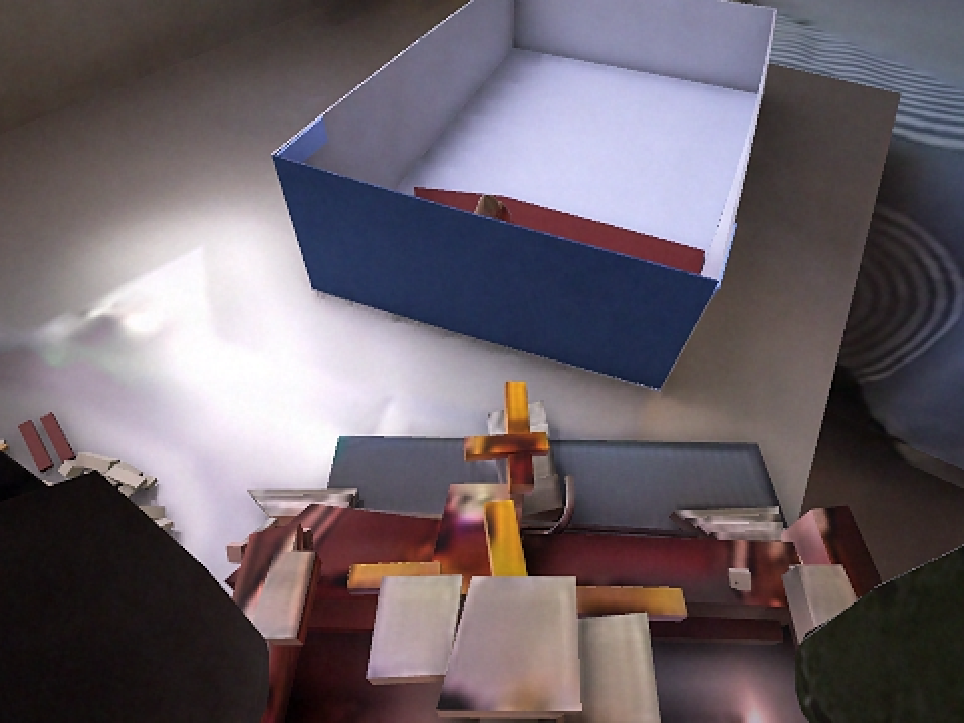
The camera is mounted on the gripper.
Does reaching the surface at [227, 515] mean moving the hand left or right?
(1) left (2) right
1
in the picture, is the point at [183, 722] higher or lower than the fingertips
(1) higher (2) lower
2
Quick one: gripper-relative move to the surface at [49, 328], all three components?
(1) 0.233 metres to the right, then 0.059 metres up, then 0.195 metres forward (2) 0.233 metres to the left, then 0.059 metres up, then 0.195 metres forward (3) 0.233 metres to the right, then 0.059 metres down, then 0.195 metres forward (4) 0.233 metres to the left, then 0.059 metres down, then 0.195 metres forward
2
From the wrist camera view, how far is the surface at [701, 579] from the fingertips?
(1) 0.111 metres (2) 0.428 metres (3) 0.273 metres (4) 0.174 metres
1
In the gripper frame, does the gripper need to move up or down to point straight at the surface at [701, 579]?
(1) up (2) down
2
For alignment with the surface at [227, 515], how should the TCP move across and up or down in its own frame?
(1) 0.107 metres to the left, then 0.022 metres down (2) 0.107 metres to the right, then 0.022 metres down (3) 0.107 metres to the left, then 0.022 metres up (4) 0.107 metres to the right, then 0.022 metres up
1
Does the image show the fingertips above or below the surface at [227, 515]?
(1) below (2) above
1
